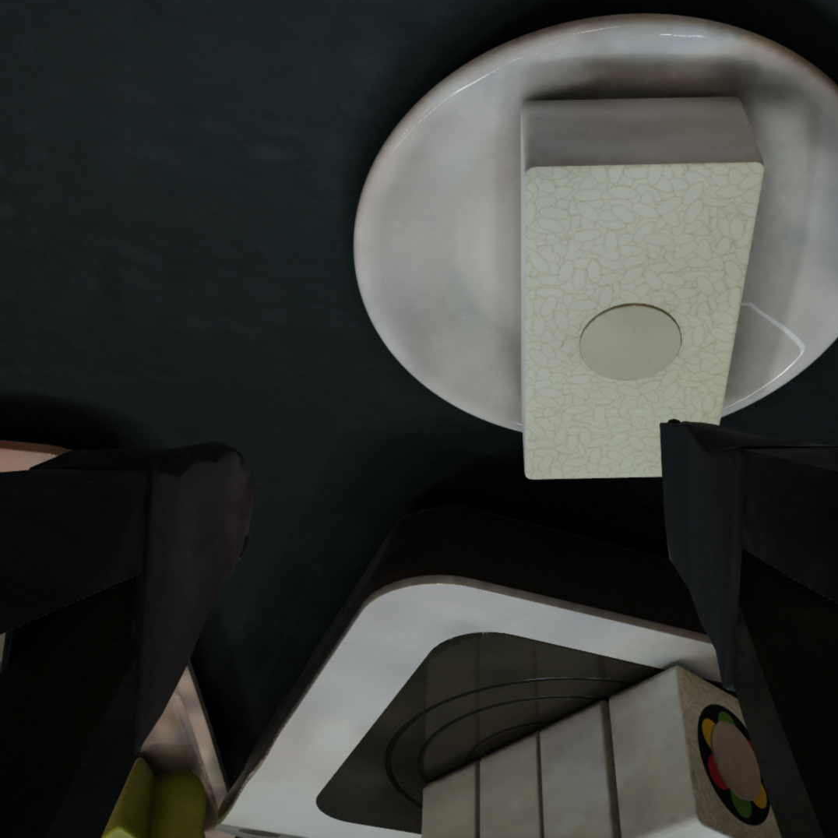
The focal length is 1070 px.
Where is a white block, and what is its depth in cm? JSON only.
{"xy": [628, 256], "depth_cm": 17.6}
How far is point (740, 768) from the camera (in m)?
0.248
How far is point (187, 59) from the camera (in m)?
0.183
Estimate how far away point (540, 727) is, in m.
0.277
